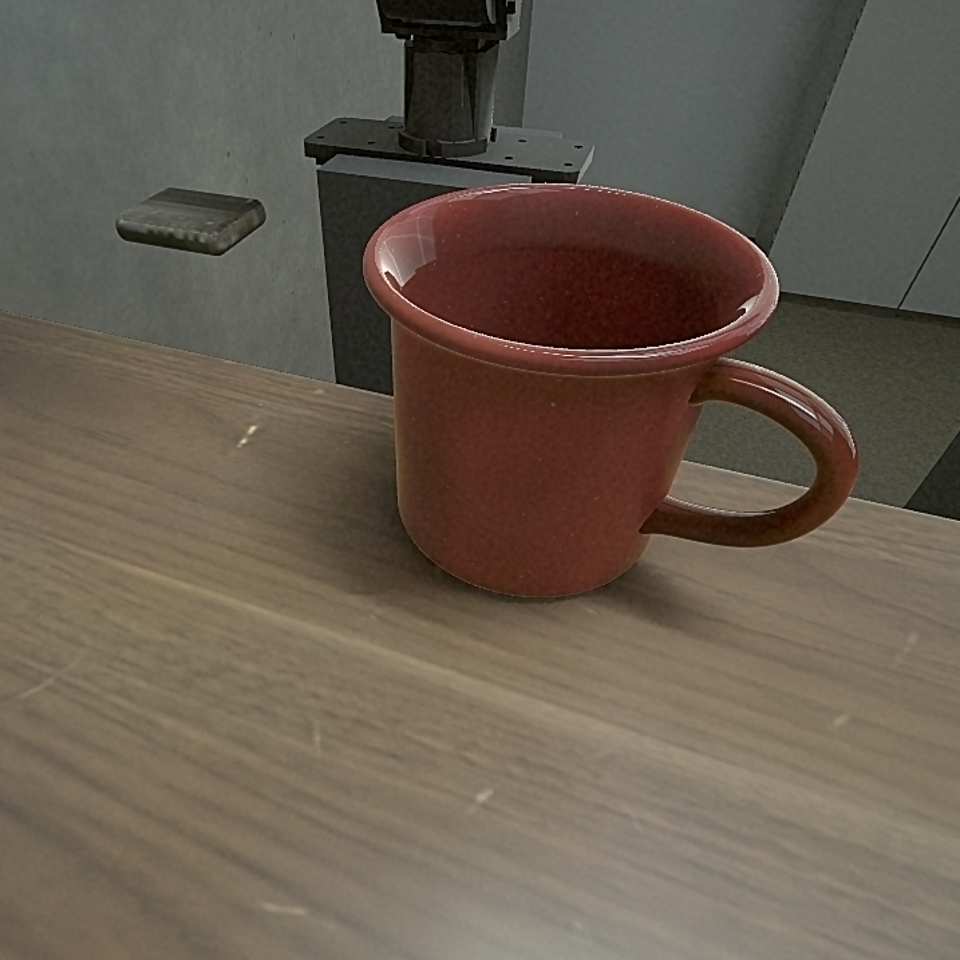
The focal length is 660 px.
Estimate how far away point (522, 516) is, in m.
0.161
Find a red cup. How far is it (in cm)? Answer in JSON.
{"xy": [565, 419], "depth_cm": 13.9}
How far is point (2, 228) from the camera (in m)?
0.695
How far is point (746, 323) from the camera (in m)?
0.130
